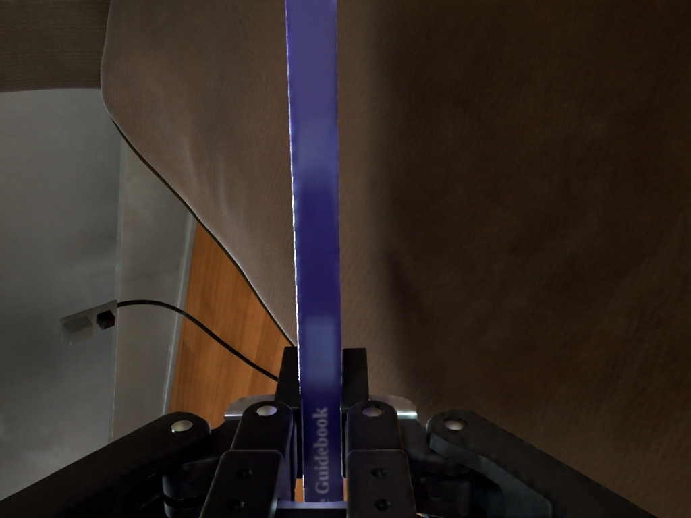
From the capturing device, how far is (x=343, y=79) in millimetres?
299

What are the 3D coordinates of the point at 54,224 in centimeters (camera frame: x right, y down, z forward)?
(-56.9, -6.7, 122.6)

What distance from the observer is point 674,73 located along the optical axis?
0.651 ft

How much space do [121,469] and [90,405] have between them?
174.2 centimetres

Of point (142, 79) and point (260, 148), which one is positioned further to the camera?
point (142, 79)

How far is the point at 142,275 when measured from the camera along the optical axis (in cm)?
146.7

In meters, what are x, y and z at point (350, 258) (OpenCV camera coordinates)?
(0.003, 0.000, 0.323)

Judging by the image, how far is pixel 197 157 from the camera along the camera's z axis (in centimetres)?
41.5

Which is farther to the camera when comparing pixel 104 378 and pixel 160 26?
pixel 104 378

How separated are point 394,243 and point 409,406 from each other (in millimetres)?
149

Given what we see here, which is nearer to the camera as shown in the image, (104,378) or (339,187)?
(339,187)

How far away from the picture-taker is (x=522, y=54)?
0.239 metres

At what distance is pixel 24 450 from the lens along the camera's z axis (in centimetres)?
163.8

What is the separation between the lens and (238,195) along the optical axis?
385 millimetres

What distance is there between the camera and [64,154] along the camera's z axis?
3.730ft

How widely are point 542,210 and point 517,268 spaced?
0.026m

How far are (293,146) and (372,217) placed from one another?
0.167 m
